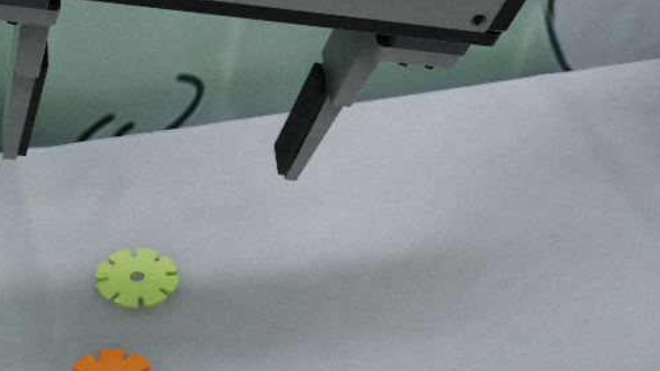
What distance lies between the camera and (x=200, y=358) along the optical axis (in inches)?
19.80

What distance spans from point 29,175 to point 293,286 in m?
0.128

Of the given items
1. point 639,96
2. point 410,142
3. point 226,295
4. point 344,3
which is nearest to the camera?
point 344,3

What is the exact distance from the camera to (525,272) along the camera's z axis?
55.4cm

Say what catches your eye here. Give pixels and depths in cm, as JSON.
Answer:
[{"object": "lime green snowflake block", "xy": [120, 282], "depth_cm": 52.6}]

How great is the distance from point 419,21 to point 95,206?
0.238 meters

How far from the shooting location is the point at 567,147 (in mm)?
621

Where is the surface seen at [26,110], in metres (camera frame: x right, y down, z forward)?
(-0.090, -0.022, 0.399)

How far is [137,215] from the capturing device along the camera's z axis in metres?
0.561

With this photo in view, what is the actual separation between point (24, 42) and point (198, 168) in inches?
8.82

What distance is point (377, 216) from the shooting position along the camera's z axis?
1.880 ft

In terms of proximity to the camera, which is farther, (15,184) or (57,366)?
(15,184)

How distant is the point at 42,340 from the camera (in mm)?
503

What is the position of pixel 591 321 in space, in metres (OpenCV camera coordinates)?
(0.103, 0.054, 0.535)

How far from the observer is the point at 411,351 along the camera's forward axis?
0.514m

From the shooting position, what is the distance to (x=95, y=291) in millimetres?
525

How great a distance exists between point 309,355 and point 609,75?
0.246 meters

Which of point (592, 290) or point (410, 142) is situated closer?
point (592, 290)
